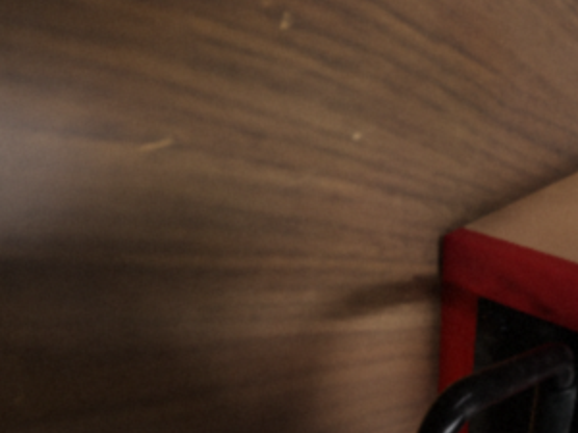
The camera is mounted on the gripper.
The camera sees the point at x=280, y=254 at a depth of 13.3 centimeters.
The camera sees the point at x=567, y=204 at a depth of 18.8 centimeters.
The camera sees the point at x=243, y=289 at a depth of 12.8 centimeters.
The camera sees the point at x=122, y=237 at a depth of 10.7 centimeters.
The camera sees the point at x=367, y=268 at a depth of 15.3 centimeters.
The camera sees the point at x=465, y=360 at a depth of 17.5 centimeters.
